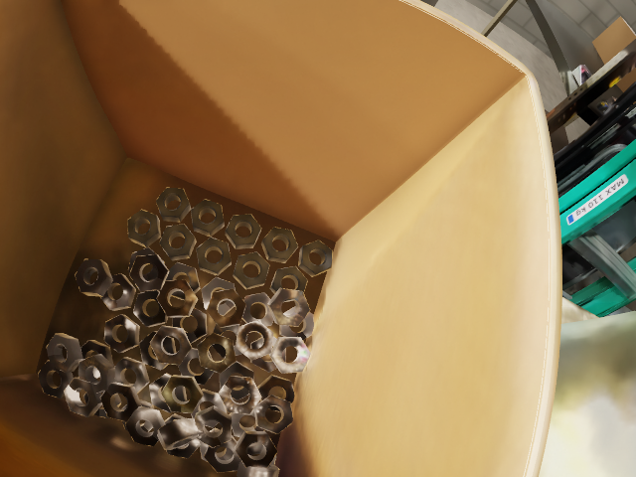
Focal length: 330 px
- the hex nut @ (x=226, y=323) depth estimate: 10.9 centimetres
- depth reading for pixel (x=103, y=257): 11.5 centimetres
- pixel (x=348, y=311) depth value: 9.3 centimetres
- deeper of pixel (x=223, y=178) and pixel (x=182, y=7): pixel (x=223, y=178)
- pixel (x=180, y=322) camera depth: 11.1 centimetres
